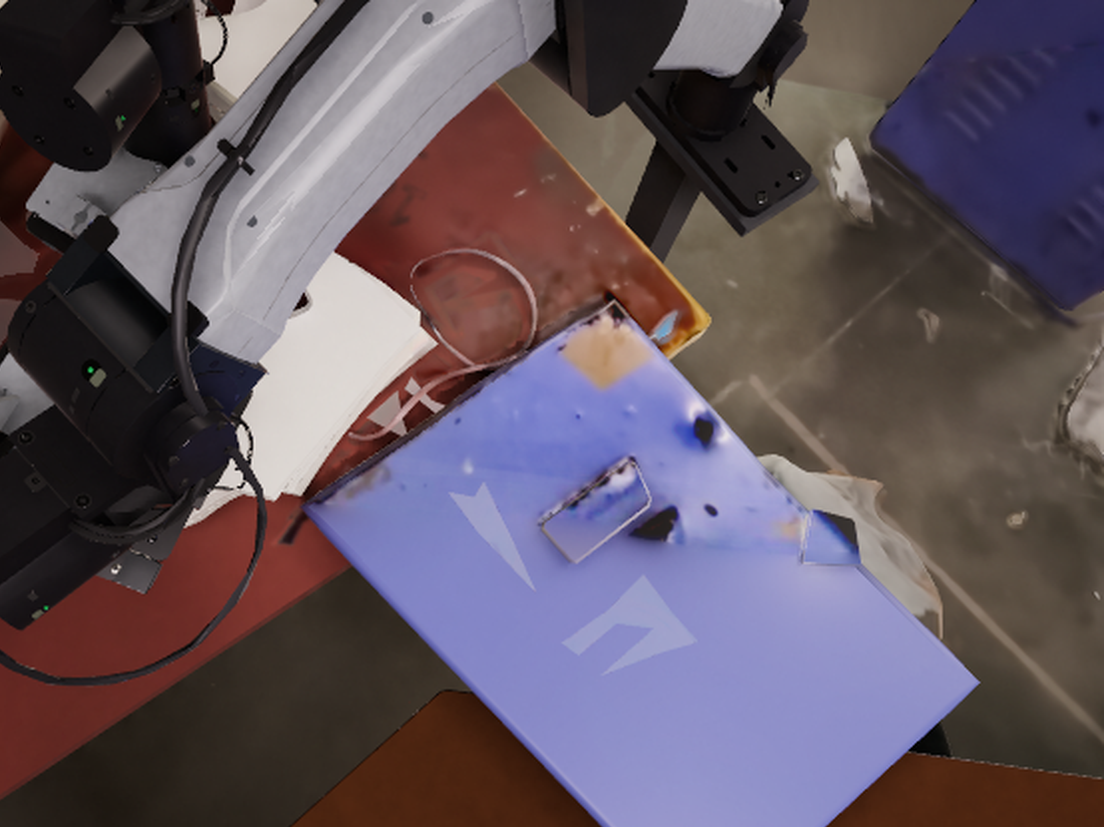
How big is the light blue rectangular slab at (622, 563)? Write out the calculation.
Actual size ≈ 38.1 cm
Opposite edges: (461, 394), (850, 802)
Size in pixels = sqrt((850 - 461)^2 + (802 - 394)^2) = 564 px
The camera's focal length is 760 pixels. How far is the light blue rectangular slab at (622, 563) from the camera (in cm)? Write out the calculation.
Depth = focal length * actual size / size in pixels = 760 * 38.1 / 564 = 51.3 cm
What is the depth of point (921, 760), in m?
0.53
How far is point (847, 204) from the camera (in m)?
1.80
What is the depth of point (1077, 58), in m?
1.41
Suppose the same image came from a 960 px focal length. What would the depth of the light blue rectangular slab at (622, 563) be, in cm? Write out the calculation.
Depth = focal length * actual size / size in pixels = 960 * 38.1 / 564 = 64.9 cm
